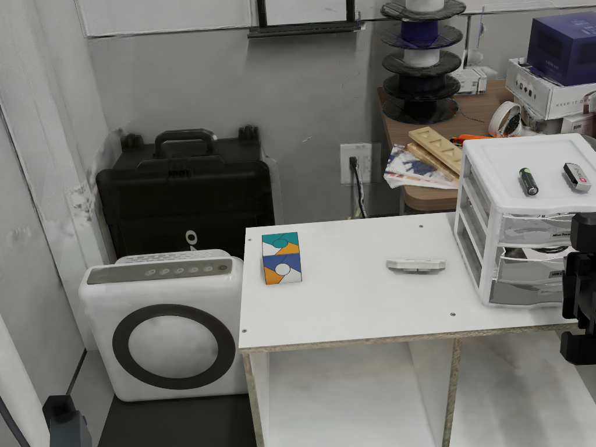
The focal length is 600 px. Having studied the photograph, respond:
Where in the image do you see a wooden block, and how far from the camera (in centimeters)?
(442,154), 131.9 centimeters

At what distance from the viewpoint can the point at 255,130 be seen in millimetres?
1854

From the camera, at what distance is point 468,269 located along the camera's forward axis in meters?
0.938

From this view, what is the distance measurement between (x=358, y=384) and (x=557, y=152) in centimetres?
56.0

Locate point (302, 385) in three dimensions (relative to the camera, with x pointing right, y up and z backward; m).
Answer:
(0.008, -0.312, -1.161)

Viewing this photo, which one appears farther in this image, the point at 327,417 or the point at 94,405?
the point at 94,405

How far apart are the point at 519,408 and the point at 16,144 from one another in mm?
1323

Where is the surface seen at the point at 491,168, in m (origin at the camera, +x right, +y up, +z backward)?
(0.275, 0.078, -0.855)

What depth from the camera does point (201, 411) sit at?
1.727 m

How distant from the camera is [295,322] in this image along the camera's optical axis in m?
0.872

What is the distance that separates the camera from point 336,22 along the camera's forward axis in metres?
1.663

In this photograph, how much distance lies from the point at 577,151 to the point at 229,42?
1121 millimetres

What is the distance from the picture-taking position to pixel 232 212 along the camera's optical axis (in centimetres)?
178.1

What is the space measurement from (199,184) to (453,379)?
41.17 inches

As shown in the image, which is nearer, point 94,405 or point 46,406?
point 46,406

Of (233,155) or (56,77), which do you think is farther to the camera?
(233,155)

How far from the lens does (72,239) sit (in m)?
1.705

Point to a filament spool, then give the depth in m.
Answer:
(425,90), 1.541 m

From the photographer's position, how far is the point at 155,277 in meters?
1.506

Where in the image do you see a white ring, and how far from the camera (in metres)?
(517, 130), 1.417 metres
